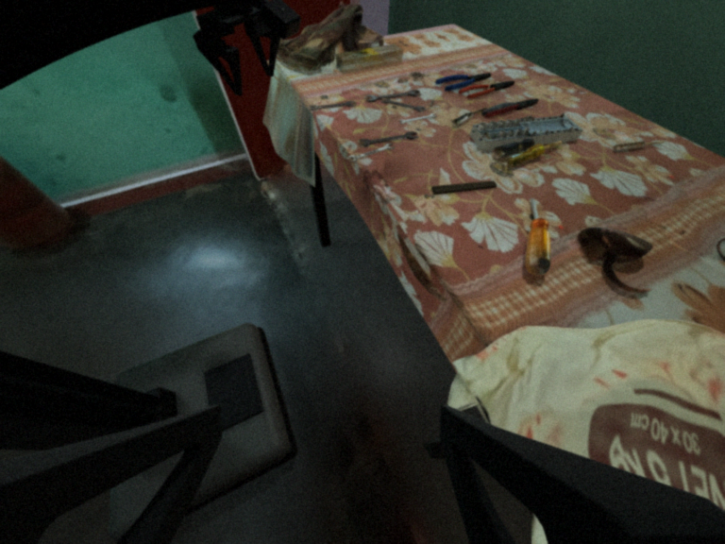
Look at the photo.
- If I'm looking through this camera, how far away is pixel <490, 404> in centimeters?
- The depth is 26.3 centimeters.
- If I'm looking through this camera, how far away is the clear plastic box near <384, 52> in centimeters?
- The depth is 72.5 centimeters.
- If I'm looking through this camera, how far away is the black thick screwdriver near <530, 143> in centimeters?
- The depth is 50.8 centimeters.
